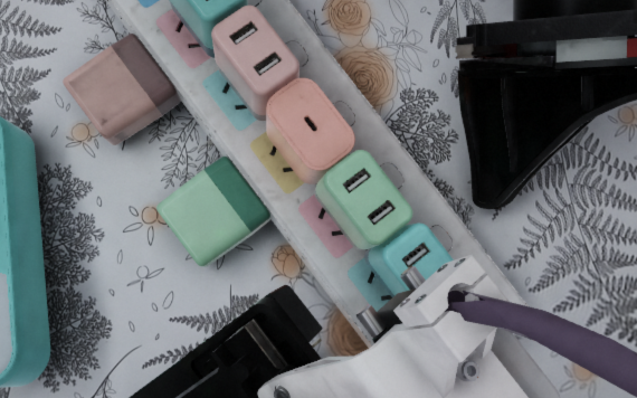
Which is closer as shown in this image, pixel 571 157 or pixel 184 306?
pixel 184 306

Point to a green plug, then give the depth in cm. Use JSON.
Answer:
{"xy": [229, 202], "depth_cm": 29.8}

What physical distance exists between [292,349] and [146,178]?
169 millimetres

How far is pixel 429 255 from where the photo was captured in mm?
257

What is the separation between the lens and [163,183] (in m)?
0.33

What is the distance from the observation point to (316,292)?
1.070 ft

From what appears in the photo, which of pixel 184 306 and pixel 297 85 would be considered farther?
pixel 184 306

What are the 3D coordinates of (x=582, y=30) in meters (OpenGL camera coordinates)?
(0.114, 0.073, -0.250)

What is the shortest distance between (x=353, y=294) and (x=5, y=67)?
23.4cm

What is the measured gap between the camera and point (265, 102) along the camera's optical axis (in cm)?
27.2

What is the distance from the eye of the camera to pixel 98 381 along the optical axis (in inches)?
12.18

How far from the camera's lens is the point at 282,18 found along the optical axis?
0.31 metres

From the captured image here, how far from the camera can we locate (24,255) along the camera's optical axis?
282 mm

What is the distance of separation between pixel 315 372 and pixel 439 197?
16.9 centimetres

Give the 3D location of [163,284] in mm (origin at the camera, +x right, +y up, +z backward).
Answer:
(-85, -47, -319)

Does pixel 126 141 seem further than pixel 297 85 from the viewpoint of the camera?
Yes

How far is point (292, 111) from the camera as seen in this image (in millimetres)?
264

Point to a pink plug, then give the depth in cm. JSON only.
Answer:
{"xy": [105, 93], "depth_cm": 30.1}

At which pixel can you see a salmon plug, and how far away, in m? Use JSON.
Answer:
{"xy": [307, 130], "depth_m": 0.263}

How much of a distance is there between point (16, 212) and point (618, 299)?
0.33 metres
